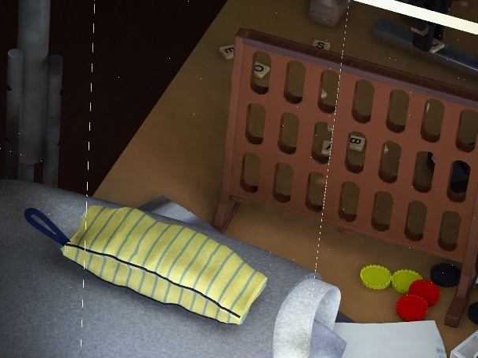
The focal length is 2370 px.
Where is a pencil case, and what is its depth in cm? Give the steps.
Position in the image: (190, 258)
Edge pixels: (26, 209), (256, 297)
Apparent span = √((256 − 26)² + (297 − 209)²) = 246 px
True span ≈ 22.6 cm
Depth = focal length × true span / apparent span = 2370 × 22.6 / 246 = 217.7 cm
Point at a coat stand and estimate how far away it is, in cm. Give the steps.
Position in the image: (42, 86)
Edge pixels: (7, 92), (61, 94)
Apparent span = √((61 − 7)² + (94 − 92)²) = 54 px
True span ≈ 7.1 cm
Depth = focal length × true span / apparent span = 2370 × 7.1 / 54 = 311.6 cm
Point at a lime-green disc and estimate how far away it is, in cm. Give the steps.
Position in the image: (381, 280)
Edge pixels: (359, 277), (391, 277)
Apparent span = 391 − 359 = 32 px
True span ≈ 3.2 cm
Depth = focal length × true span / apparent span = 2370 × 3.2 / 32 = 237.0 cm
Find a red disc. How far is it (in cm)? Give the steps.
Position in the image: (411, 312)
Edge pixels: (395, 307), (427, 307)
Apparent span = 427 − 395 = 32 px
True span ≈ 3.1 cm
Depth = focal length × true span / apparent span = 2370 × 3.1 / 32 = 229.6 cm
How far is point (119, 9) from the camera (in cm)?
395.1
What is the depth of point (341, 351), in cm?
223.7
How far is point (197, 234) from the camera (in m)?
2.202
